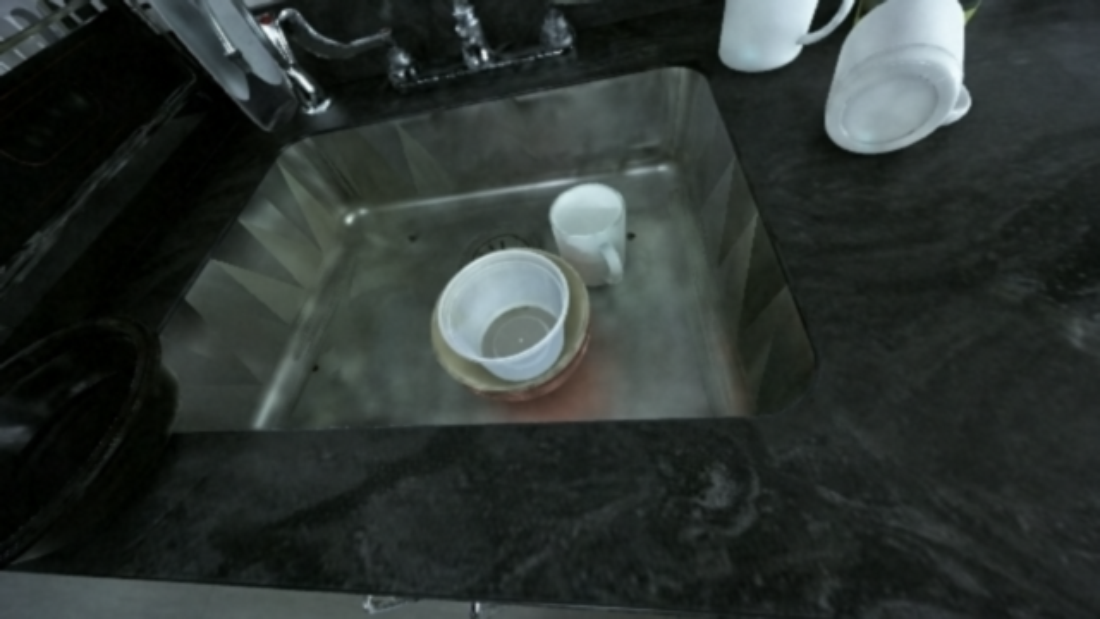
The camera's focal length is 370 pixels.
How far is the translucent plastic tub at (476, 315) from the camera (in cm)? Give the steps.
True size ≈ 11.8 cm
Opposite edges: (450, 281), (563, 337)
Apparent size = √((563 - 450)² + (337 - 281)²) = 126 px
Distance = focal length × true size / apparent size = 370 × 11.8 / 126 = 34.7 cm
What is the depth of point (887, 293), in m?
0.221
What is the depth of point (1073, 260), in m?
0.210
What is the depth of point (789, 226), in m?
0.260
